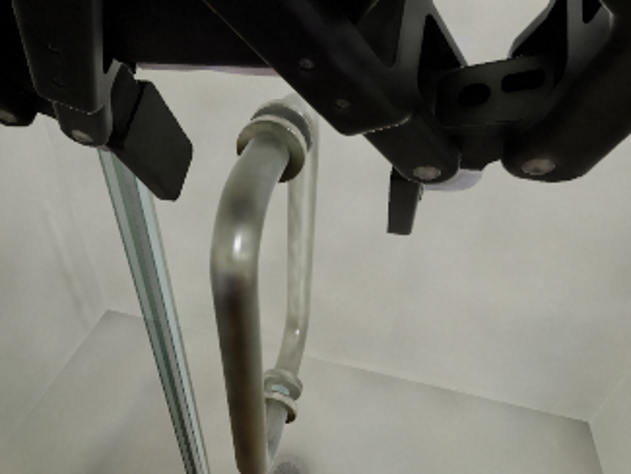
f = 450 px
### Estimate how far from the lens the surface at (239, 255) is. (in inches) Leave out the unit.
6.2

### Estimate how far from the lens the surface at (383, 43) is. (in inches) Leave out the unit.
2.9

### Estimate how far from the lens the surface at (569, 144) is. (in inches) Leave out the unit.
3.0

